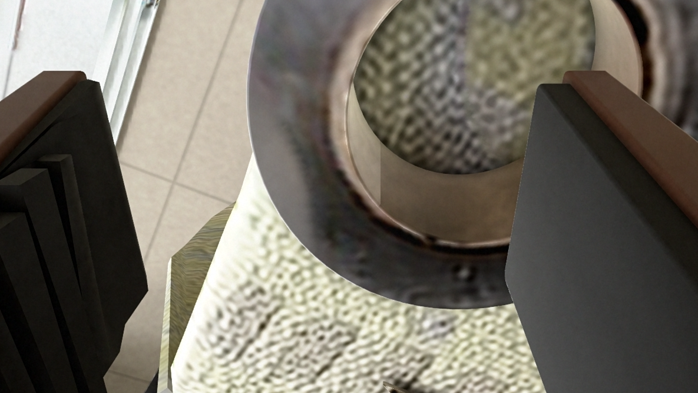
Distance of the point at [512, 102] from the lens?
Approximately 10.7 cm
What's the distance to the point at [413, 167] from the camera position?
Approximately 11.1 cm
Of the point at [120, 306] and the point at [306, 229], which is a longer way from the camera?
The point at [306, 229]
Is the point at [495, 275] less than 6 cm away from where the picture was taken?
No
Find the distance between the point at [18, 358] and the camera.
Approximately 4.2 cm
depth of the point at [571, 63]
Approximately 10.3 cm
Please give distance of the point at [571, 63] from the point at [495, 275].
Approximately 3.8 cm
